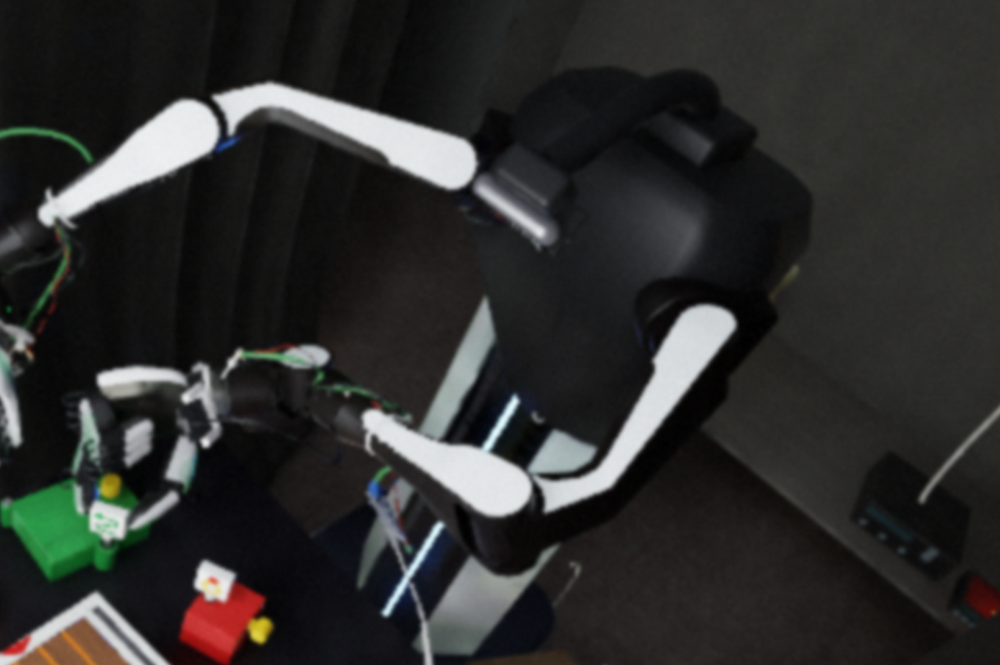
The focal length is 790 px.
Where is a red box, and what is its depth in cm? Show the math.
Pixel: (208, 627)
Edges: (209, 654), (249, 588)
Apparent span = √((249 - 209)² + (654 - 588)²) = 77 px
True span ≈ 7.5 cm
Distance from the camera = focal length · true span / apparent span = 790 · 7.5 / 77 = 76.9 cm
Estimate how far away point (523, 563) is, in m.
0.70
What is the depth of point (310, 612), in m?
0.88
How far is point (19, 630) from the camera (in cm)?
75.3
